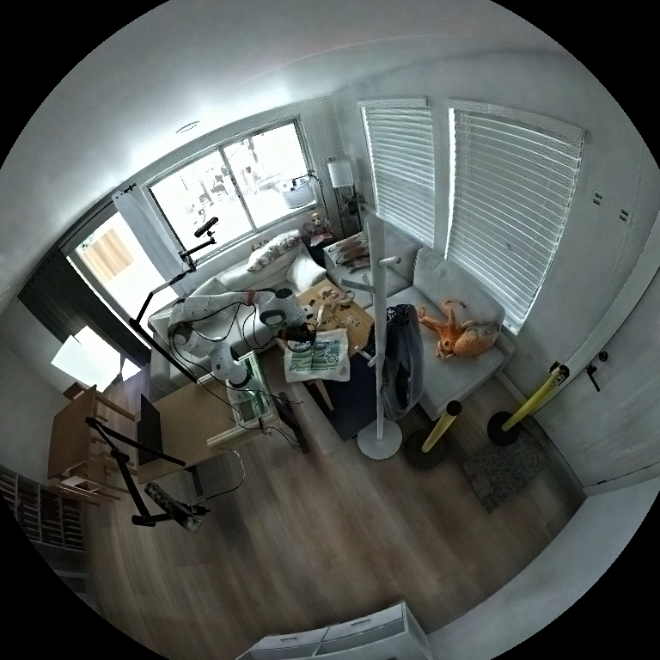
* **the dark jacket near (395,381) depth (from camera):** 0.8 metres
* **distance from the patterned cushion near (346,248) to the coat stand near (380,432):** 1.8 metres
* **depth to the coat stand near (380,432):** 1.7 metres
* **estimated depth of the drawer near (398,607):** 0.9 metres
